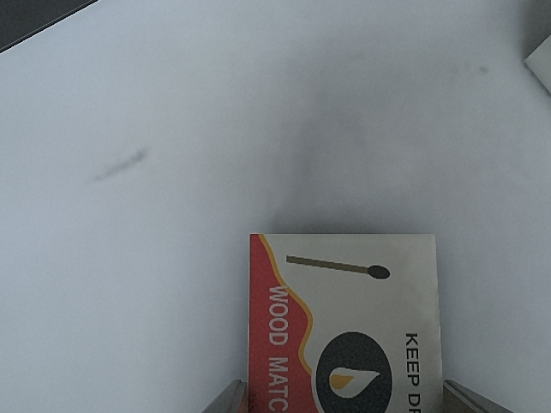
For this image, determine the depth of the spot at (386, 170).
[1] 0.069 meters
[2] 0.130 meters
[2] 0.130 meters
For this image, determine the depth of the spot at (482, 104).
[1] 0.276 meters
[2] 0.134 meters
[2] 0.134 meters
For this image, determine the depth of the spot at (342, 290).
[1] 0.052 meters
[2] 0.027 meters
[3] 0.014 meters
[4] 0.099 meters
[4] 0.099 meters
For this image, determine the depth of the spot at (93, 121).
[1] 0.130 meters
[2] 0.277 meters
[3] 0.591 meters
[1] 0.130 meters
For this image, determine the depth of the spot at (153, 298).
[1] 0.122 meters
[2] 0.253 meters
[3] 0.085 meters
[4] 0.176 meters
[1] 0.122 meters
